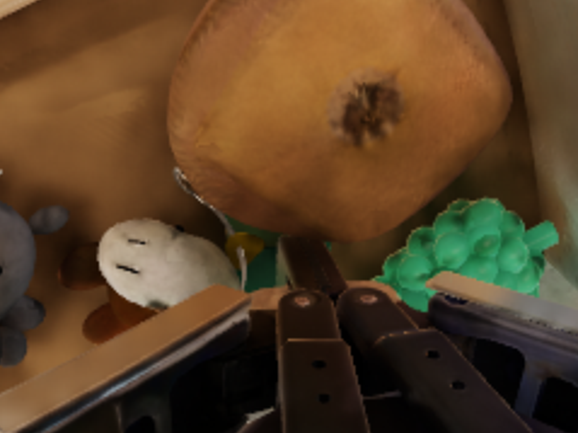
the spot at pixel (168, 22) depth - 16.8 cm.
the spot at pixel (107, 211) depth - 19.2 cm.
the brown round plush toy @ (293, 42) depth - 11.3 cm.
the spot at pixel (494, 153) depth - 20.0 cm.
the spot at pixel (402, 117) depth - 13.0 cm.
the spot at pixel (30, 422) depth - 7.8 cm.
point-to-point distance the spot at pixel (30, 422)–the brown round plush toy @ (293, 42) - 8.1 cm.
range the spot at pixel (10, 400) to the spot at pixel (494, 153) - 16.9 cm.
